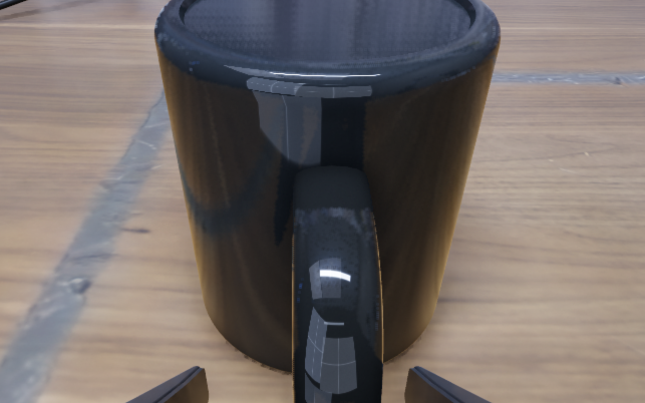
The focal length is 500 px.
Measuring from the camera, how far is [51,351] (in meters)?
0.168

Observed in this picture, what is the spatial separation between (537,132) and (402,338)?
18.1cm

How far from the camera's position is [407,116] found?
0.108m

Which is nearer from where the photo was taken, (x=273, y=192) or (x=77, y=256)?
(x=273, y=192)

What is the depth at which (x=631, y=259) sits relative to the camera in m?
0.211

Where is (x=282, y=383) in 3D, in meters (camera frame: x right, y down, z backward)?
(-0.013, 0.059, -0.161)

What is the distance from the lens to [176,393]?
9.4 centimetres

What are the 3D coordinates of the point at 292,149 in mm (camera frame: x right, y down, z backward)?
(-7, -11, -109)

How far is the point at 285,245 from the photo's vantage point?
127 mm

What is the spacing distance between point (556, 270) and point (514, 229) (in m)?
0.026

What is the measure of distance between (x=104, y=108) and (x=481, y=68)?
25.8 centimetres

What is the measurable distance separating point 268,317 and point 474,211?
126 mm

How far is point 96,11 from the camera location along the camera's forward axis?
451mm

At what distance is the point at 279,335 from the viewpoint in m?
0.151

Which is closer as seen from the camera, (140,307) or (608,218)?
(140,307)

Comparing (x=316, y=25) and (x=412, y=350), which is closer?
(x=316, y=25)

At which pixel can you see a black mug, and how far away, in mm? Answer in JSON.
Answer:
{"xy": [356, 177], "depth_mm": 109}

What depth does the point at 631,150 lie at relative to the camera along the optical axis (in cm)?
27.8
